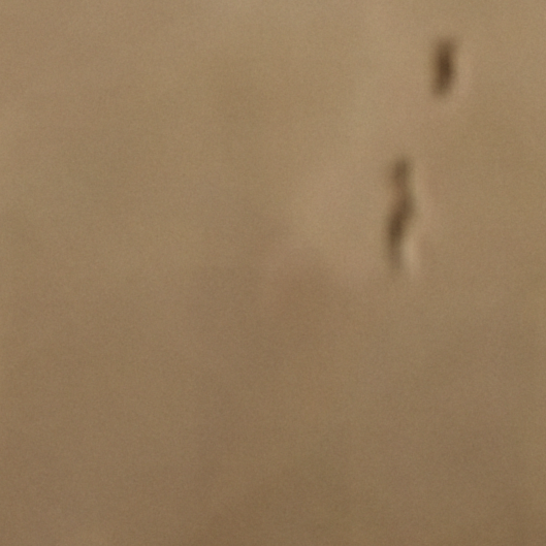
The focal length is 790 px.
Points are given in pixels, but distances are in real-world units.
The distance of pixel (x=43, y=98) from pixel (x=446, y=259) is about 3.3 centimeters.
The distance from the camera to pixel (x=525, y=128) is 6.0 centimeters.
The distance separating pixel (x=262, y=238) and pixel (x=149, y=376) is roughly 1.4 centimeters.
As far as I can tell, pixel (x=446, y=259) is 6.1 centimeters from the camera.
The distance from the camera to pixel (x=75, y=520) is 6.2 centimeters.
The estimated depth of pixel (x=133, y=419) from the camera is 6.1 centimeters.
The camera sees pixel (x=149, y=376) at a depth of 6.1 centimeters.
